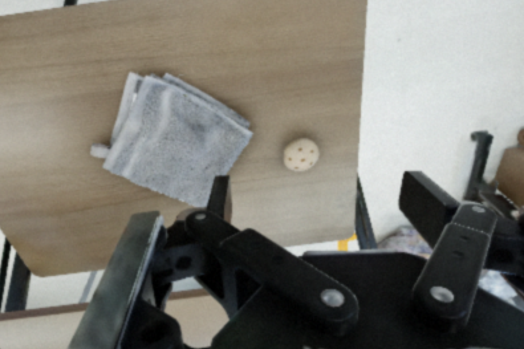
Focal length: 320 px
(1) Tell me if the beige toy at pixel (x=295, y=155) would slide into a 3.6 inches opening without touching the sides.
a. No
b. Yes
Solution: b. Yes
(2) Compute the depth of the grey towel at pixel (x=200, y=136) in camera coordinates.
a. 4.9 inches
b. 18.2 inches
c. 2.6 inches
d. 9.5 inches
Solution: b. 18.2 inches
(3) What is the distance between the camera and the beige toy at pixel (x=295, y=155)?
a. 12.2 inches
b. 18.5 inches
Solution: b. 18.5 inches
